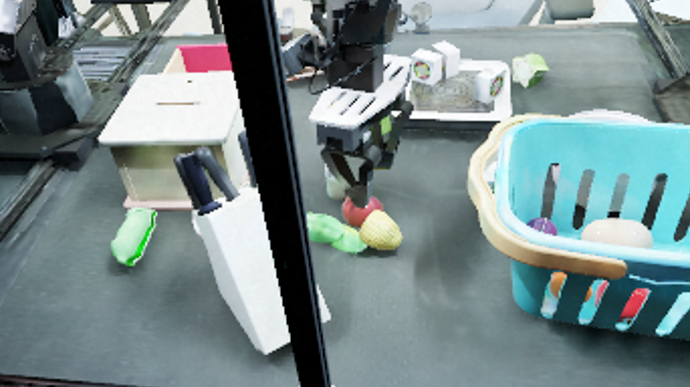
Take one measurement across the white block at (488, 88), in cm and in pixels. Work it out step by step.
Real span ≈ 5.0 cm
Opposite edges: (486, 102), (492, 64)
Apparent span = sqrt((492 - 486)^2 + (102 - 64)^2) = 38 px
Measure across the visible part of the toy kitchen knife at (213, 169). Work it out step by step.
Real span ≈ 5.5 cm
Opposite edges: (198, 147), (234, 199)
Apparent span = sqrt((234 - 198)^2 + (199 - 147)^2) = 63 px
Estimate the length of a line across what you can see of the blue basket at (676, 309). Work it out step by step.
Real span ≈ 19.4 cm
Opposite edges: (641, 334), (655, 123)
Apparent span = sqrt((655 - 641)^2 + (334 - 123)^2) = 211 px
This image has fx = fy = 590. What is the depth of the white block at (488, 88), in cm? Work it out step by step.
Distance = focal length * real span / apparent span = 590 * 5.0 / 38 = 77.6 cm
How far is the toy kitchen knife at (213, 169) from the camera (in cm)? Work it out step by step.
Distance = focal length * real span / apparent span = 590 * 5.5 / 63 = 51.5 cm
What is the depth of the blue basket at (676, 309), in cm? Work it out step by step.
Distance = focal length * real span / apparent span = 590 * 19.4 / 211 = 54.2 cm
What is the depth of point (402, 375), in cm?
52.0
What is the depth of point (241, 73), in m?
0.267
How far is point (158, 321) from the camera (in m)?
0.595
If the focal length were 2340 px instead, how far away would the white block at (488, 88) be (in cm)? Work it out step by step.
Distance = focal length * real span / apparent span = 2340 * 5.0 / 38 = 307.9 cm
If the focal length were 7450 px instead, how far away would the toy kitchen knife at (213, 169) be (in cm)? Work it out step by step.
Distance = focal length * real span / apparent span = 7450 * 5.5 / 63 = 650.4 cm
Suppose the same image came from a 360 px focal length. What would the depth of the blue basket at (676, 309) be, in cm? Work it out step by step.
Distance = focal length * real span / apparent span = 360 * 19.4 / 211 = 33.1 cm
